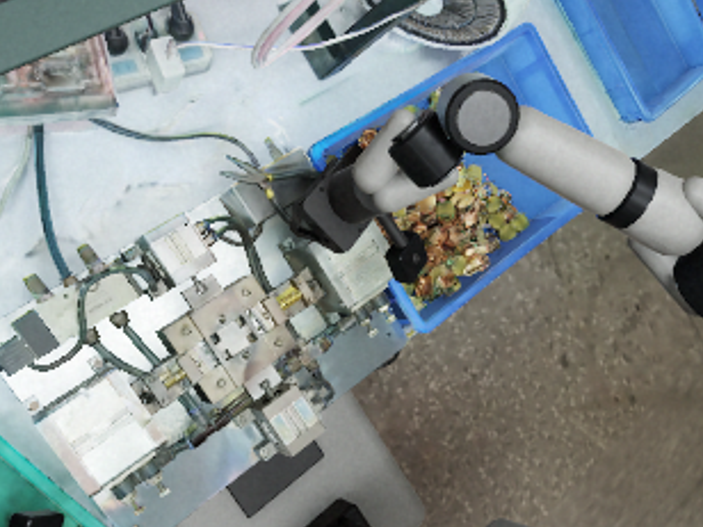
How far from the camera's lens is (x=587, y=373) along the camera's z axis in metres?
2.065

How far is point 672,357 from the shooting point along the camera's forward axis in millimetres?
2215

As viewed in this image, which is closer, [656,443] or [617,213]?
[617,213]

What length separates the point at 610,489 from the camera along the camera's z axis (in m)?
2.051

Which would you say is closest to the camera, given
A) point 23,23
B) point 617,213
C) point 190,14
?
point 23,23

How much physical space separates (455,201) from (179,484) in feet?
1.687

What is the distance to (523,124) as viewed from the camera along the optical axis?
601 millimetres

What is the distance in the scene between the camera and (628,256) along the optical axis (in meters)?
2.186

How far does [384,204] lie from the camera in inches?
26.23

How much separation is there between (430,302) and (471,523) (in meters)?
1.074

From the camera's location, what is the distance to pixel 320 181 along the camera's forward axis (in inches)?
28.03

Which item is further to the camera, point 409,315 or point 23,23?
point 409,315

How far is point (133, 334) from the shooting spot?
80.9 cm

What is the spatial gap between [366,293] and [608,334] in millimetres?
1492

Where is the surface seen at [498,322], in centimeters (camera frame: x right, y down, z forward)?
(41.8, 16.7, 195.6)

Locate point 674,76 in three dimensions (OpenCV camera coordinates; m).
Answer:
(0.609, -0.350, 1.305)

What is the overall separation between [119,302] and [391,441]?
112.4 centimetres

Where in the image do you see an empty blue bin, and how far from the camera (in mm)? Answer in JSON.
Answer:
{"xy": [621, 14], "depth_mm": 1266}
